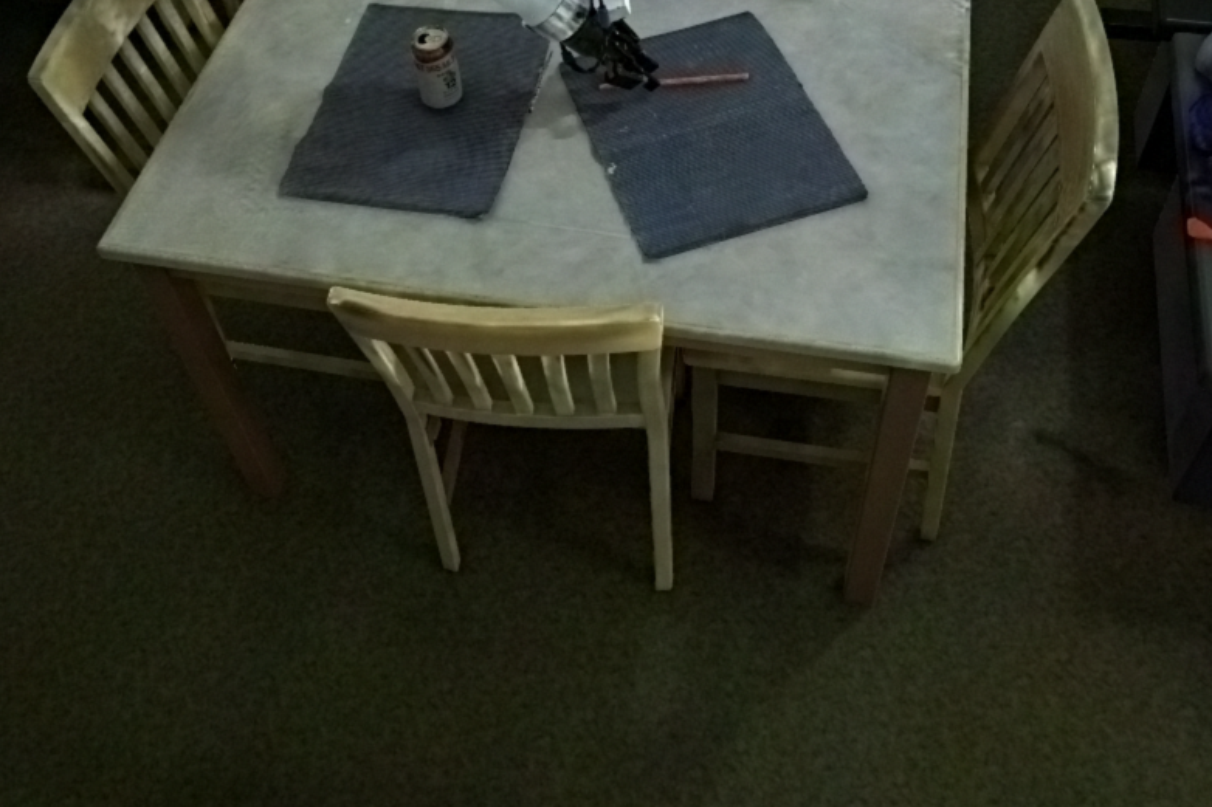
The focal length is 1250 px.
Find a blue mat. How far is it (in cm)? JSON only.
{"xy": [719, 147], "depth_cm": 181.2}
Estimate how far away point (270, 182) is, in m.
1.857
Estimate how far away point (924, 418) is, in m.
2.343
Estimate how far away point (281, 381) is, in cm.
254.1
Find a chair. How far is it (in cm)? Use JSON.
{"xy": [597, 383], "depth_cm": 167.4}
